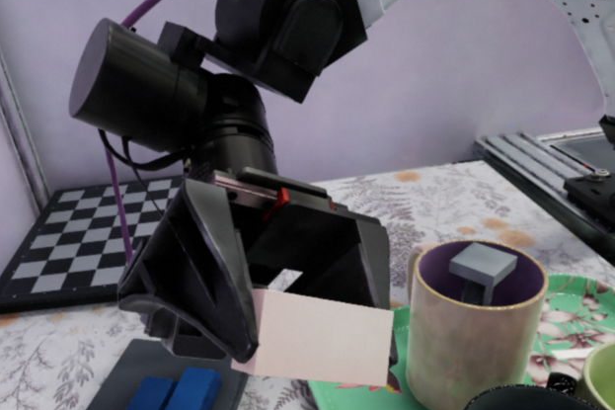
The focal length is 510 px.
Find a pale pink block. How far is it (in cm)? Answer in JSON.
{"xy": [349, 353], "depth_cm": 20.7}
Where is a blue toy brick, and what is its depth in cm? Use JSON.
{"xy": [189, 391], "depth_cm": 42.0}
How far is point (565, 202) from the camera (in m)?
0.66
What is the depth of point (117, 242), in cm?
67.4
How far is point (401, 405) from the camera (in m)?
0.42
